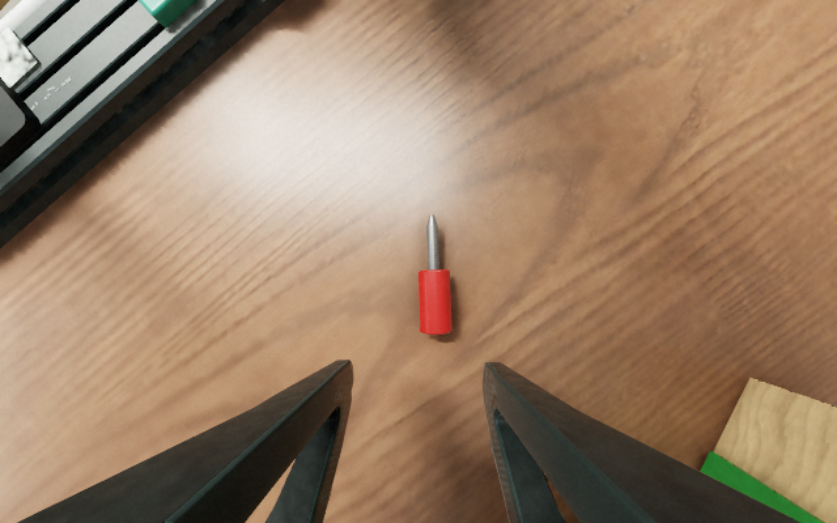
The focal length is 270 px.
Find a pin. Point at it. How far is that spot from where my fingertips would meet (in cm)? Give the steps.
Where the fingertips would meet: pixel (415, 378), depth ≈ 8.9 cm
Pin: pixel (434, 281), depth ≈ 12.6 cm
Forward = object depth - fingertip depth = 12.6 - 8.9 = 3.7 cm
Right of the fingertips ≈ 0.8 cm
Down from the fingertips ≈ -2.8 cm
Total distance = √(forward² + right² + down²) = √(3.7² + 0.8² + (-2.8)²) = 4.7 cm
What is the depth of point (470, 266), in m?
0.141
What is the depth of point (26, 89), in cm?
13.4
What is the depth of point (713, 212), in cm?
13.7
